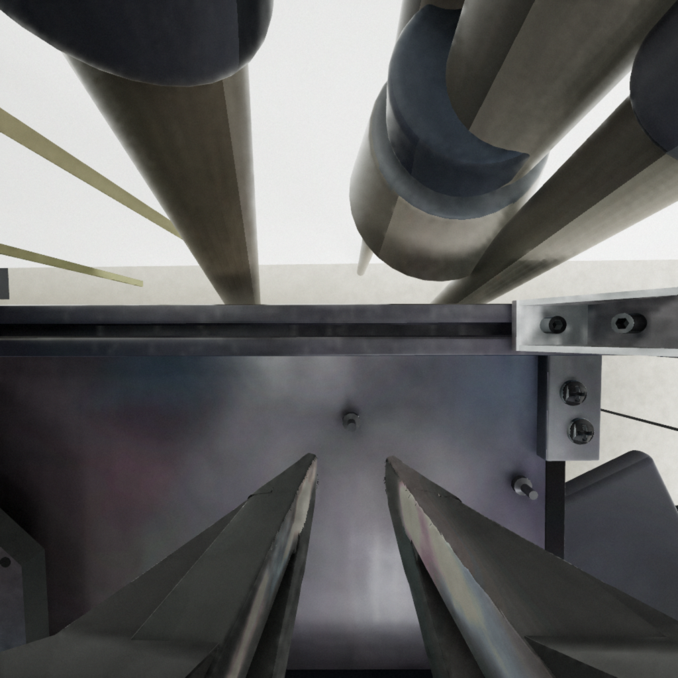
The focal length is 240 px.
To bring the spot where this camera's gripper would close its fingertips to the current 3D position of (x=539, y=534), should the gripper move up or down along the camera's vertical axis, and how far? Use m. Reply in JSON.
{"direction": "down", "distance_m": 0.047}

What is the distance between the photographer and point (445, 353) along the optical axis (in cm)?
9.3

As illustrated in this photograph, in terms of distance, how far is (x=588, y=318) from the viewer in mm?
89

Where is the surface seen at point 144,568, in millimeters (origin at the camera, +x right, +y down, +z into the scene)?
(-93, 109, 116)

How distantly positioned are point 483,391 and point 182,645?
122 millimetres

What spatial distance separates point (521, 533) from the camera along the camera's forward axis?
115 millimetres

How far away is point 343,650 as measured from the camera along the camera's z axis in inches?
4.62

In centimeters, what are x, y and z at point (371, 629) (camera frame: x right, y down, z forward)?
(1.5, 13.9, 11.7)

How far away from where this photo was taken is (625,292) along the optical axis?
72mm

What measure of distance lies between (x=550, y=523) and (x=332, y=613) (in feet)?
0.37

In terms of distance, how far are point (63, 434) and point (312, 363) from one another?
0.399 feet

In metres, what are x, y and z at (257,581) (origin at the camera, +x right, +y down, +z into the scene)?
(-0.011, 0.034, 0.035)

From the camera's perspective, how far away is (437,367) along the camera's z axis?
0.11 m

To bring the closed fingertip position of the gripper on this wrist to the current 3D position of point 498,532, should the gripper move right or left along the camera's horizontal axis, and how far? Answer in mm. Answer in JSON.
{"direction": "right", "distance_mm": 25}

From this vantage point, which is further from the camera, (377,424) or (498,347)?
(377,424)

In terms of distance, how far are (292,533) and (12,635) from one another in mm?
134

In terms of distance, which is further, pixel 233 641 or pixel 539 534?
pixel 539 534

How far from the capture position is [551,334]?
9.0cm

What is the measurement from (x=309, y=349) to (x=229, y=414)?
0.180 feet

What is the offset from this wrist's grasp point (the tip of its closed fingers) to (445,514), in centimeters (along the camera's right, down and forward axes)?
(1.8, -1.0, -2.8)

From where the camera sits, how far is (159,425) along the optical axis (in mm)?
115

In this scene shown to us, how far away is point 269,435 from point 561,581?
103mm

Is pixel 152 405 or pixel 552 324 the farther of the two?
pixel 152 405

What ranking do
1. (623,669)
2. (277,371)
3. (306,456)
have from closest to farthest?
(623,669)
(306,456)
(277,371)

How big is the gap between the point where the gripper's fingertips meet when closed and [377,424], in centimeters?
4.0

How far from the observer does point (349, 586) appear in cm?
11.6

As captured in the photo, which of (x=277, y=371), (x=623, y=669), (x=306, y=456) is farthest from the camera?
(x=277, y=371)
